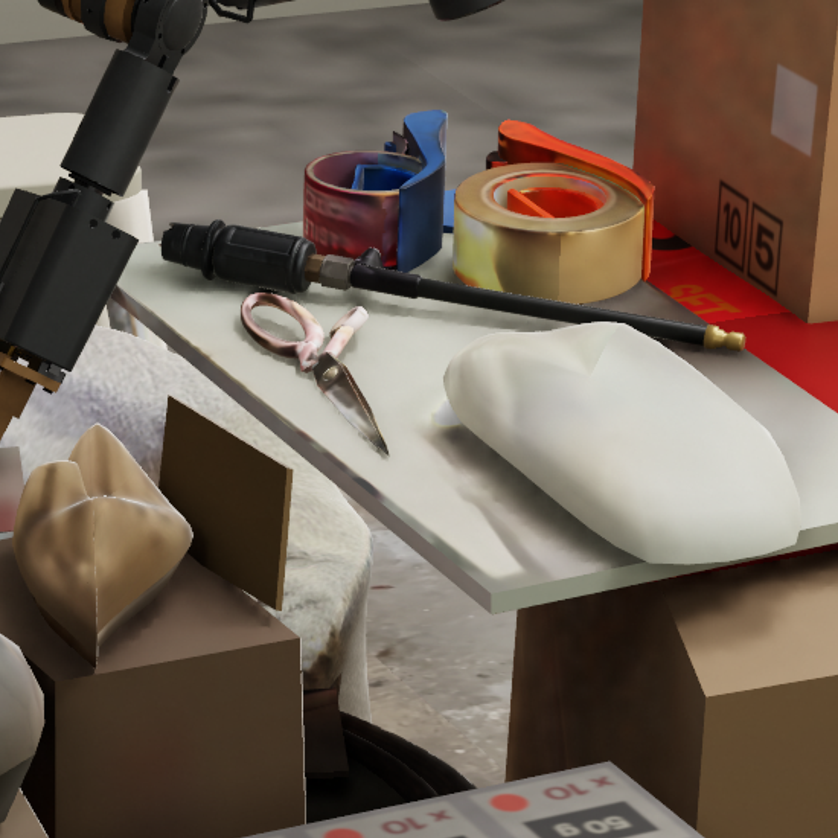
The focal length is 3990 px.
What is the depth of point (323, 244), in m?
2.62
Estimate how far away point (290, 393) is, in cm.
241.6
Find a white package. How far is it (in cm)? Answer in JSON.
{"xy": [599, 434], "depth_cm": 225.8}
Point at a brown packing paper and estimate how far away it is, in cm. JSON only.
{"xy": [115, 559], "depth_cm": 210.5}
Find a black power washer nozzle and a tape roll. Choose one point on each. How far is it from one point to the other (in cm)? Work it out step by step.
Black power washer nozzle: pixel (232, 262), depth ≈ 256.1 cm
Tape roll: pixel (520, 239), depth ≈ 254.8 cm
Gap across the image ≈ 18.5 cm
Depth gap = 256.1 - 254.8 = 1.3 cm
Straight-line distance = sqrt(gap across the image^2 + depth gap^2) = sqrt(18.5^2 + 1.3^2) = 18.5 cm
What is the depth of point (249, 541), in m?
2.17
